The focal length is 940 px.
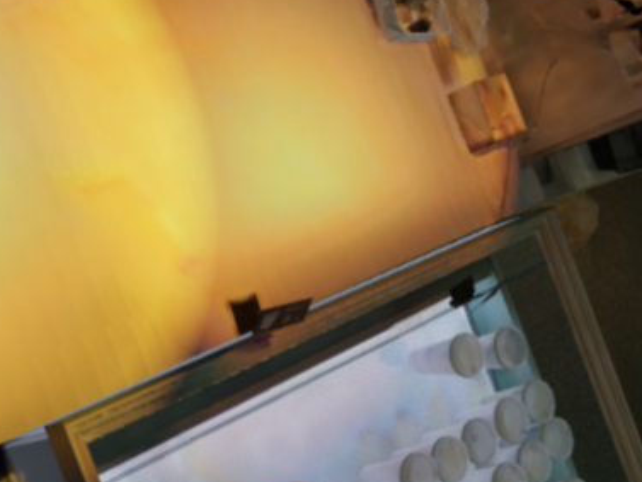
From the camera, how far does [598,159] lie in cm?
203.7

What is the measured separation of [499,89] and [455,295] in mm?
411

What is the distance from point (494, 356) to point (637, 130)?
0.64 m

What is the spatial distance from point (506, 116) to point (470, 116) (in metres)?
0.07

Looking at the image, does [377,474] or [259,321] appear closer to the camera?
[259,321]

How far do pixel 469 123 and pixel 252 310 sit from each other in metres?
0.66

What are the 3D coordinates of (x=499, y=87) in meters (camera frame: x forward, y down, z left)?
(1.816, -0.293, -0.343)

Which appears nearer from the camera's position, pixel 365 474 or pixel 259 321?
pixel 259 321

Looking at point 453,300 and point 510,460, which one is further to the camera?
point 510,460

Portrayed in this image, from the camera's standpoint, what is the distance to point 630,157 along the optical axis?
214.9 cm

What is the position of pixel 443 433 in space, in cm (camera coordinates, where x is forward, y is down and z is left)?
(191.3, 39.2, -25.0)

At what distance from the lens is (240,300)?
4.537ft

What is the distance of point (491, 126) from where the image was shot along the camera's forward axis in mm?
1757

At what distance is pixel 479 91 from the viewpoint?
1.74 metres

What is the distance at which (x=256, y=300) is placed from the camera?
140.1 centimetres

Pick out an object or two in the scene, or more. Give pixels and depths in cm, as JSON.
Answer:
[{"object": "brown box", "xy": [494, 92], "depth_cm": 180.2}, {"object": "white cup", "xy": [452, 455], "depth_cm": 179.7}]

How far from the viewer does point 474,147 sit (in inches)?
71.03

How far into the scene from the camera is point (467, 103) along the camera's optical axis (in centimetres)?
178.6
